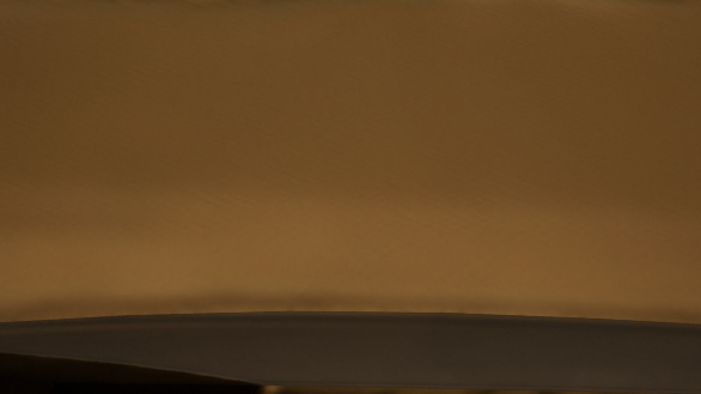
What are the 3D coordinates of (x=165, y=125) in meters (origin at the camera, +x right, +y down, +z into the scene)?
(-0.033, -0.013, 0.124)

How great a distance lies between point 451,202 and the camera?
4.50 inches

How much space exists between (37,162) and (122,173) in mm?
15

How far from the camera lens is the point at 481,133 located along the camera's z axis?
0.400 feet

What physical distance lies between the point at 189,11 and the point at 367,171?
2.15 inches

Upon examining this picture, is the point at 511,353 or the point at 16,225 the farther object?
the point at 511,353

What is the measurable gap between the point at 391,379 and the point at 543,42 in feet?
0.303

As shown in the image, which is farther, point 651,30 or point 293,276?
point 651,30

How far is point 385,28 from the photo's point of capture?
136mm

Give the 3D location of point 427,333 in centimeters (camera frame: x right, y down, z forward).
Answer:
(1.4, 2.4, 12.3)

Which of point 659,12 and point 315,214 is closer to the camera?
point 315,214

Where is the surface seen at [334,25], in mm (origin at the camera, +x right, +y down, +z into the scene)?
(-3, -34, 137)

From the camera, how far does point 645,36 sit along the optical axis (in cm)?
13.5

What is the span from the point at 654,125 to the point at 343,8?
64 mm

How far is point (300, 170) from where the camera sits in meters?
0.118

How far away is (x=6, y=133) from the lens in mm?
122

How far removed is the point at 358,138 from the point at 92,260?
1.90 inches

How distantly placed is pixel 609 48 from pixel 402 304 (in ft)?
0.220

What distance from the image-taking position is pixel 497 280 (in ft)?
0.355

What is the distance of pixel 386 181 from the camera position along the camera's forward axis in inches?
4.60

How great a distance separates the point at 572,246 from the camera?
0.110 m
